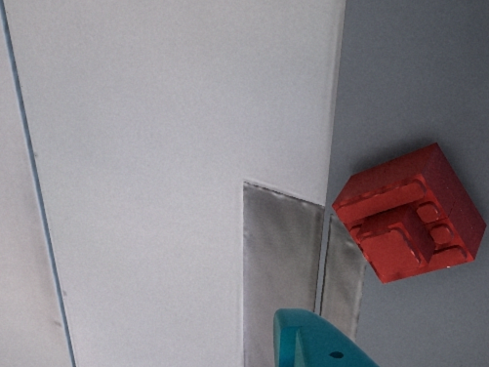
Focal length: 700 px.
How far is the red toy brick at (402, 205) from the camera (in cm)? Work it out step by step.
Real size ≈ 3.7 cm
Edges: (378, 165), (441, 269)
Size in the image = √((441 - 378)² + (269 - 165)²) = 122 px
Depth = focal length × real size / size in the image = 700 × 3.7 / 122 = 21.2 cm
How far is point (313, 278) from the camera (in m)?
0.272
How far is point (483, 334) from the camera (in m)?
0.243
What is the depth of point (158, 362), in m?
0.355
